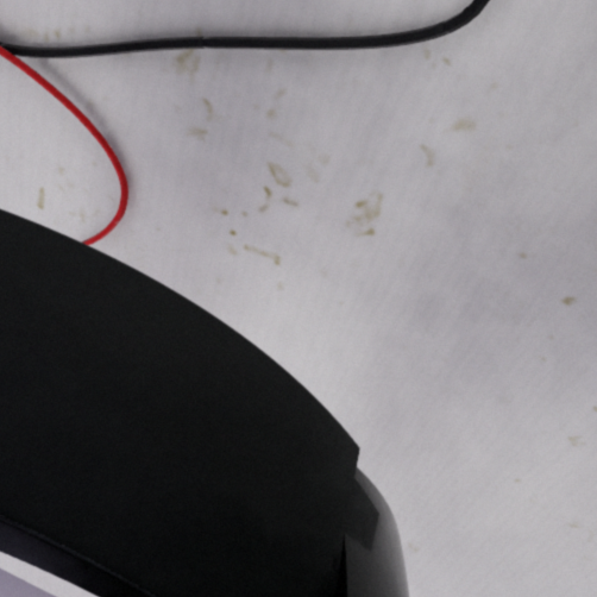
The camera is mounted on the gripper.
[INFO] pixel (347, 32) rearward offset from pixel (140, 451) (metres): 0.18
[INFO] depth to pixel (521, 428) (metres): 0.33
[INFO] dist pixel (460, 115) to pixel (347, 32) (metres): 0.04
[INFO] distance camera to pixel (371, 263) (metres): 0.31
[INFO] farther item, pixel (266, 584) vs pixel (460, 115): pixel (460, 115)
[INFO] pixel (55, 41) camera depth (metres): 0.30
[INFO] pixel (140, 451) distance from pixel (521, 428) (metres): 0.29
